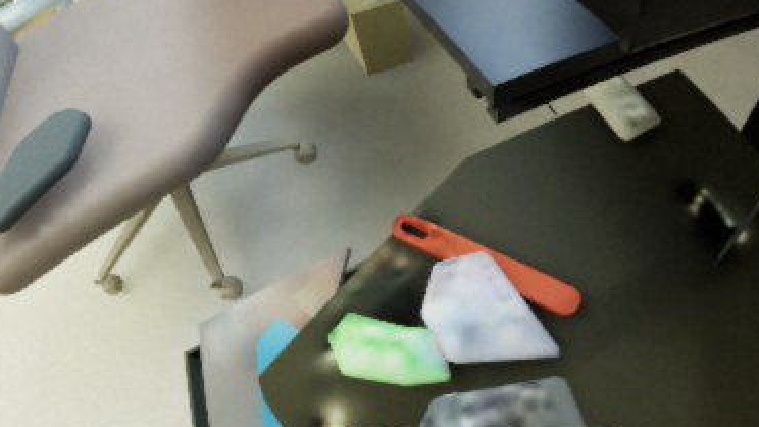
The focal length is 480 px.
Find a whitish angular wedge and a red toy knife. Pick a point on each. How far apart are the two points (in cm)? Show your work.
Whitish angular wedge: at (456, 295), depth: about 35.2 cm
Red toy knife: at (443, 248), depth: about 39.2 cm
Gap in the image plane: about 3.7 cm
Depth gap = 39.2 - 35.2 = 4.0 cm
Total distance = sqrt(gap in the image plane^2 + depth gap^2) = sqrt(3.7^2 + 4.0^2) = 5.4 cm
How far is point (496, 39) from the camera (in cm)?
12.0
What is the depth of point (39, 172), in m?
0.420
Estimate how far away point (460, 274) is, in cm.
36.0
